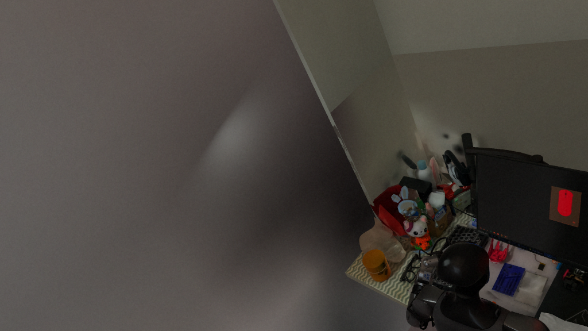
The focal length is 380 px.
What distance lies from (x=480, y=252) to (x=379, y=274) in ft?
2.262

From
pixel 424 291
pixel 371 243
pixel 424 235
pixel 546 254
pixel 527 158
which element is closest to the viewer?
pixel 424 291

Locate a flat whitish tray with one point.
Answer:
[534,284]

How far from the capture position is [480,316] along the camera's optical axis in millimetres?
1022

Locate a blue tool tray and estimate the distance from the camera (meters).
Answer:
[508, 272], 1.453 meters

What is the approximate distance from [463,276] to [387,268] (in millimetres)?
709

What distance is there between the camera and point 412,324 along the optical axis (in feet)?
4.331

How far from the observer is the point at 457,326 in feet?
3.487

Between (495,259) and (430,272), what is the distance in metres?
0.331

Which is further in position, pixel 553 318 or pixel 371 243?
pixel 371 243

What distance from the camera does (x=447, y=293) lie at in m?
1.132

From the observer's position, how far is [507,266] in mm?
1471

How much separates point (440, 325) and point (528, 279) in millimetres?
519

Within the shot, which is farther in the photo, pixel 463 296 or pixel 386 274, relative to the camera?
pixel 386 274

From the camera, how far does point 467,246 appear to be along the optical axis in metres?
1.019

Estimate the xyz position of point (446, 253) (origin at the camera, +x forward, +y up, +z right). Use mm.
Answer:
(1024, -235, 406)

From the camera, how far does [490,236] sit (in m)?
1.438

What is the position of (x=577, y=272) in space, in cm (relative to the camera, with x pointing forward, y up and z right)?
(132.2, -36.7, 97.7)

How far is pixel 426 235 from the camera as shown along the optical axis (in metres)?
1.650
